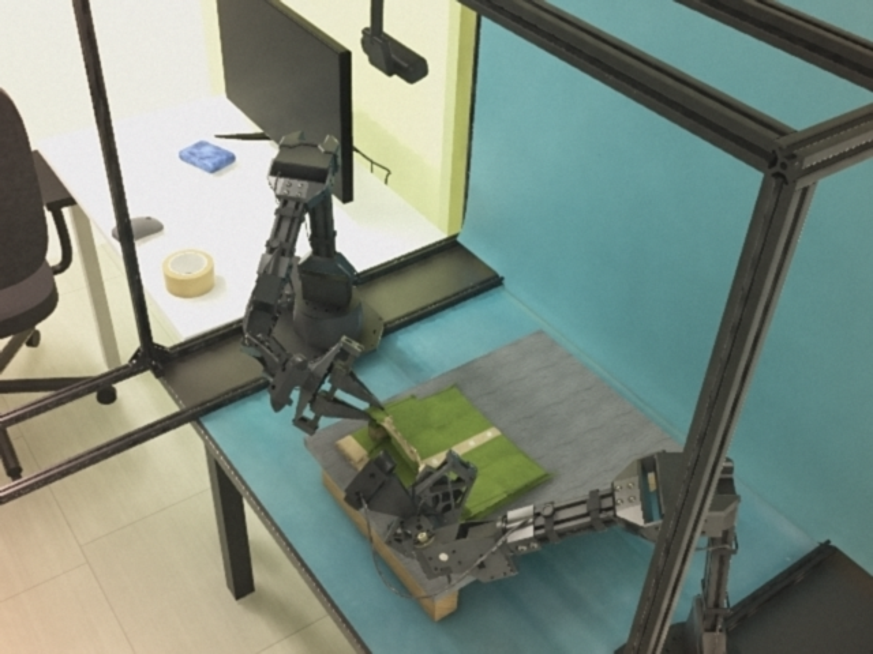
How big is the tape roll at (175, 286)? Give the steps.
Real size: about 10.4 cm
Edge pixels: (162, 273), (215, 273)
Apparent size = 215 - 162 = 53 px
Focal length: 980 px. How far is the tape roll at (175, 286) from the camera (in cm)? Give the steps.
Depth = focal length * real size / apparent size = 980 * 10.4 / 53 = 192.3 cm
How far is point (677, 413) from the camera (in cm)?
177.5
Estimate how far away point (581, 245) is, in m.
1.855
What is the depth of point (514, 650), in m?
1.413
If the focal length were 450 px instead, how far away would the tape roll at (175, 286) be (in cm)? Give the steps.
Depth = focal length * real size / apparent size = 450 * 10.4 / 53 = 88.3 cm
